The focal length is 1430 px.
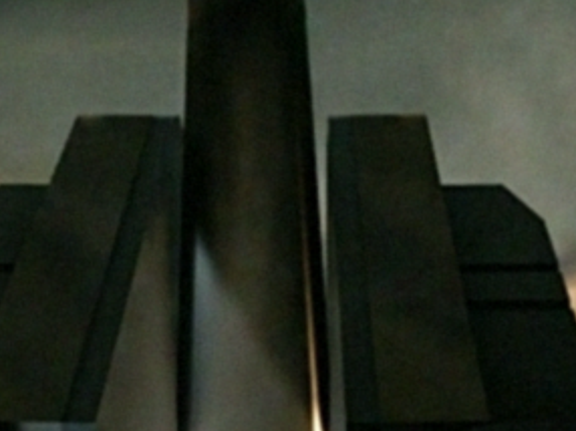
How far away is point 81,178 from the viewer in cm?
8.8

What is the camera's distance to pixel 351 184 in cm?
8.7

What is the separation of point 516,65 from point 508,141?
2.8cm

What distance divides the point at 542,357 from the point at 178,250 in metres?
0.030

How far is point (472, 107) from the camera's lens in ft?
1.093

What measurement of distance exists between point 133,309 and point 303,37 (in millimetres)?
19

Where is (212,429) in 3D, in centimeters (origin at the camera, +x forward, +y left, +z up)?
(9.9, 0.5, -1.5)

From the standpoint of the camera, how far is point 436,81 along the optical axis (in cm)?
34.5

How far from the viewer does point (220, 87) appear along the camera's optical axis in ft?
0.277

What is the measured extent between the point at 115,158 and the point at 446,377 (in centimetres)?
3.0

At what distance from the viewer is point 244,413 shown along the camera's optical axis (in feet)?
0.322

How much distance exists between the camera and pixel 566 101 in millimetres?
320

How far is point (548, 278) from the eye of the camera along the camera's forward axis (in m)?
0.085

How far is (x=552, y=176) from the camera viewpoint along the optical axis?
0.305 meters

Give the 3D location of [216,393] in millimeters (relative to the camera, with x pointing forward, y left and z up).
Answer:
(97, 5, -12)

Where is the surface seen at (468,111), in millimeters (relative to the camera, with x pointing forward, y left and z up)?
(332, -42, 24)
